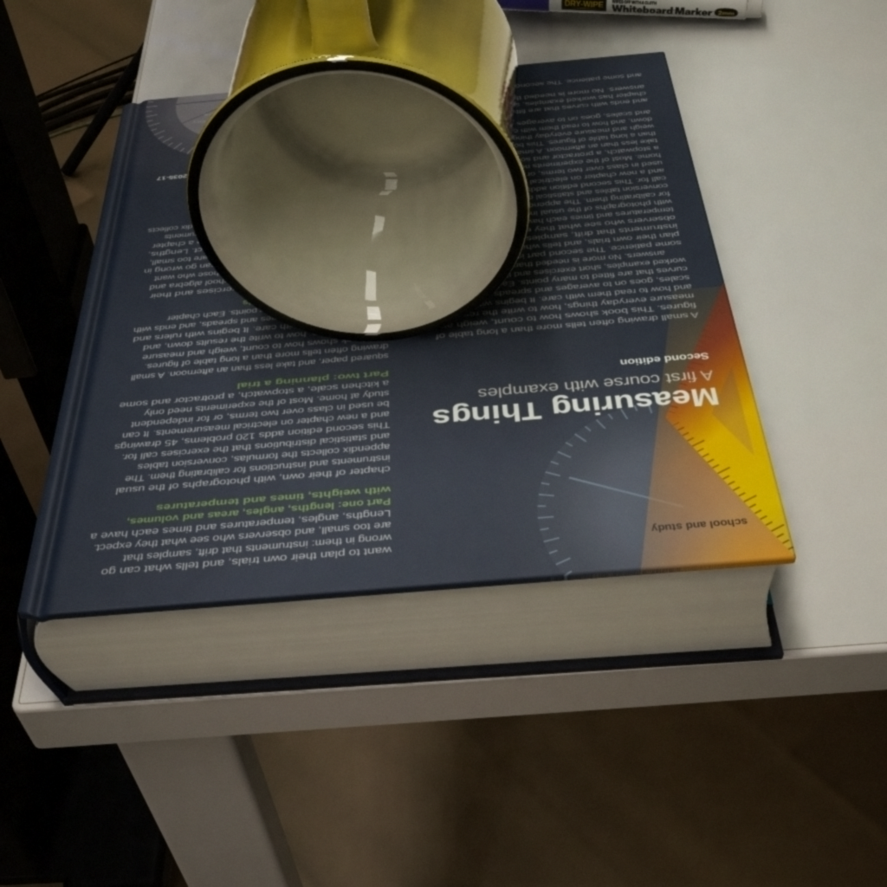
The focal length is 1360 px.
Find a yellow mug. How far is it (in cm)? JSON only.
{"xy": [366, 191], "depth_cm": 46.1}
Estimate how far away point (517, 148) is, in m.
0.48
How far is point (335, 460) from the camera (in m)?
0.39
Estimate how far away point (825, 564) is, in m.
0.41
